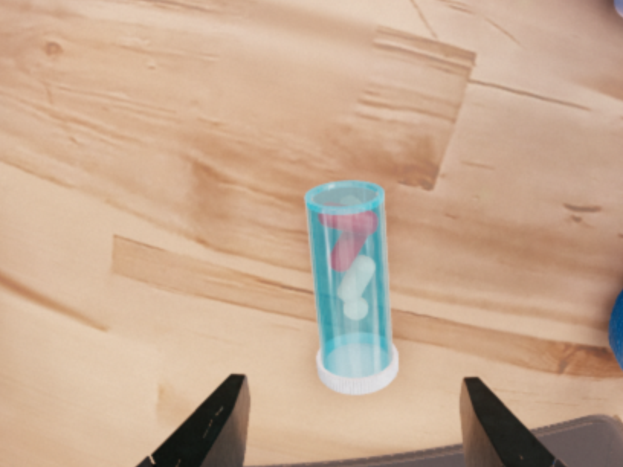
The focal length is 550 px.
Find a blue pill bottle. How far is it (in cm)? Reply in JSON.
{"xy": [353, 261], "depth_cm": 14.7}
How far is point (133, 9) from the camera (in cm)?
14.8
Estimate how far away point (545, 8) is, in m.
0.148
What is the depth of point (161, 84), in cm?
15.6
